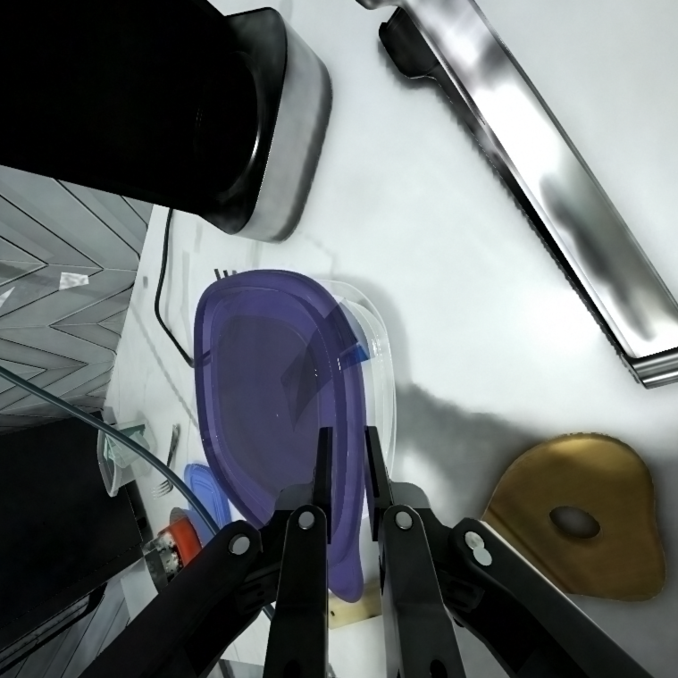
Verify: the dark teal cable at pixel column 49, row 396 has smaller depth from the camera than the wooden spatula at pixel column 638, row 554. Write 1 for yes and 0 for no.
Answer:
0
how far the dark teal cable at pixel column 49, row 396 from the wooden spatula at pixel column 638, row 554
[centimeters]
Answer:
The distance is about 50.8 centimeters.
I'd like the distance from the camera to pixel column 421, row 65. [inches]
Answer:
I'd estimate 6.0 inches.
